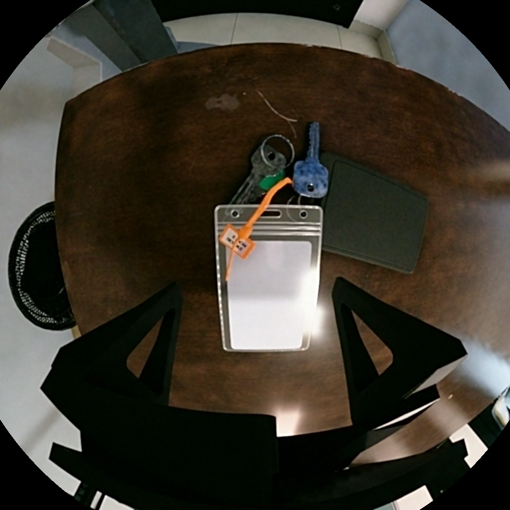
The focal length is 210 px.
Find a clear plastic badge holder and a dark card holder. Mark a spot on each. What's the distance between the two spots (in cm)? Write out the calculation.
Clear plastic badge holder: at (265, 290), depth ≈ 13.7 cm
Dark card holder: at (387, 238), depth ≈ 13.0 cm
Offset across the image ≈ 9.5 cm
Depth offset = 13.7 - 13.0 = 0.7 cm
Total distance = √(offset across the image² + depth offset²) = √(9.5² + 0.7²) = 9.5 cm
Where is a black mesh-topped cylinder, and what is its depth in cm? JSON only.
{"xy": [39, 252], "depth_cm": 27.7}
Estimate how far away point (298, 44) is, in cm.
10.7
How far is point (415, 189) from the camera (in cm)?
12.9
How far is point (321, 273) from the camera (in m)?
0.14
